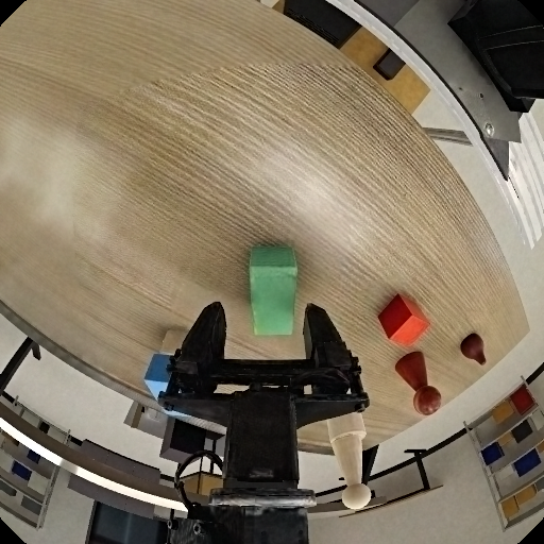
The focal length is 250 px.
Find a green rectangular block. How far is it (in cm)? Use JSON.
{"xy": [273, 304], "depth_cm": 16.6}
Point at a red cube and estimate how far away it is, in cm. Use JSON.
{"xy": [404, 312], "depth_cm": 18.4}
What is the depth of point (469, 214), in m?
0.162
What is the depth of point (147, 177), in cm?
14.8
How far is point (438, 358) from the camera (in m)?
0.258
